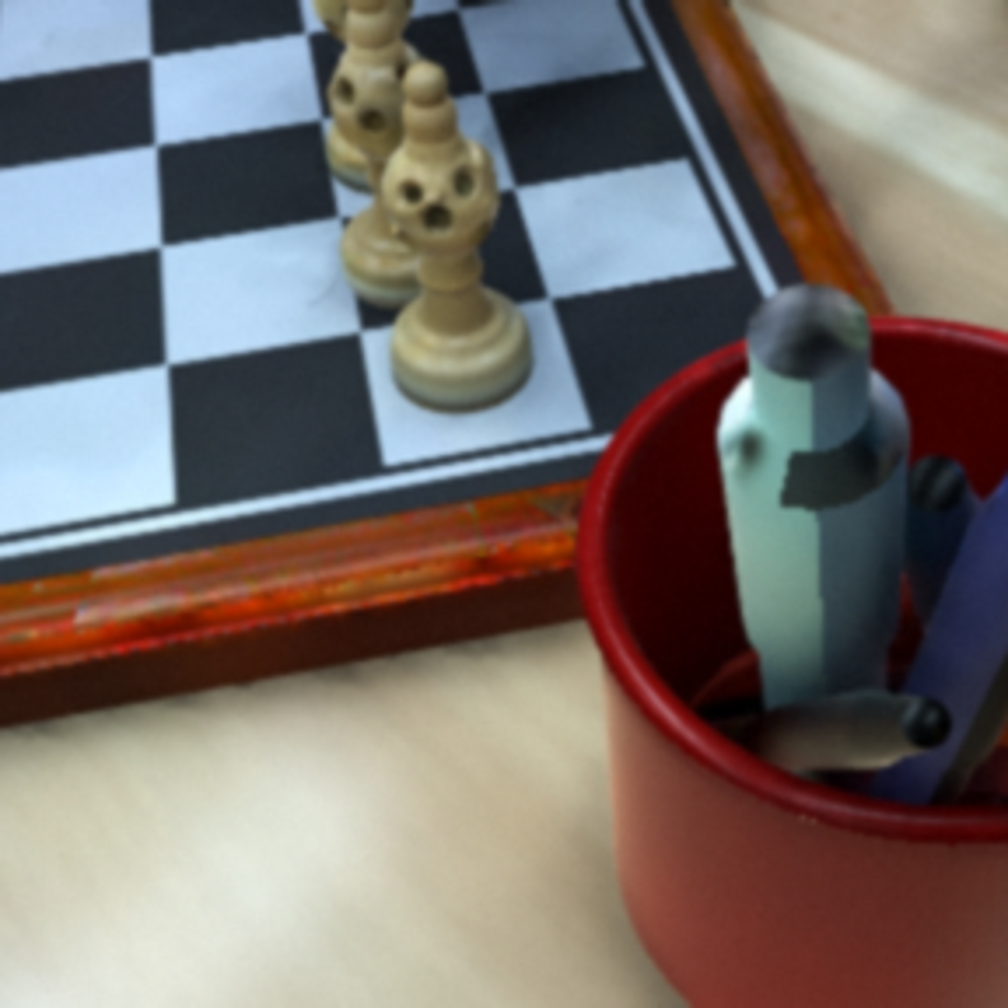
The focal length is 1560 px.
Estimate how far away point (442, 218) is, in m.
0.276
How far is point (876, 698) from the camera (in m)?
0.139
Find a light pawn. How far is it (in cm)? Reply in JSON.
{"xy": [439, 337], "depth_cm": 29.6}
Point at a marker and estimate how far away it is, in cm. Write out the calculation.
Location: (775, 439)
Edges: (728, 504), (905, 480)
Size in pixels = √((905 - 728)² + (504 - 480)²) = 179 px
True size ≈ 1.7 cm
Depth = focal length × true size / size in pixels = 1560 × 1.7 / 179 = 14.8 cm
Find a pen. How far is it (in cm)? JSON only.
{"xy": [904, 726], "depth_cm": 12.8}
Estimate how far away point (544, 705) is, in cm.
28.1
